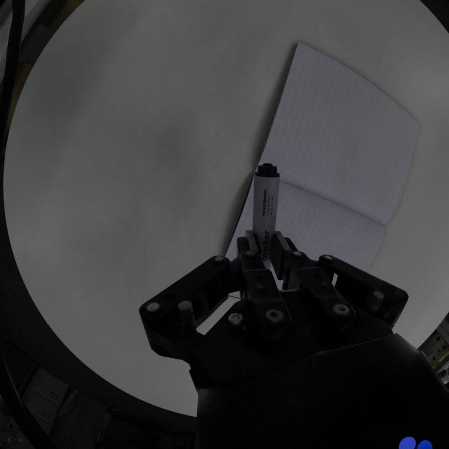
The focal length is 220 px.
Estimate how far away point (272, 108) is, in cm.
22.1
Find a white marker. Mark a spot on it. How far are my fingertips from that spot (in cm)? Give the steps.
Where the fingertips would meet: pixel (261, 242), depth ≈ 16.8 cm
White marker: pixel (268, 183), depth ≈ 13.9 cm
Forward = object depth - fingertip depth = 13.9 - 16.8 = -2.9 cm
Right of the fingertips ≈ 0.0 cm
Down from the fingertips ≈ -4.1 cm
Distance = √(forward² + right² + down²) = √((-2.9)² + 0.0² + (-4.1)²) = 5.0 cm
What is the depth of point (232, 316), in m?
0.073
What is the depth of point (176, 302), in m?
0.083
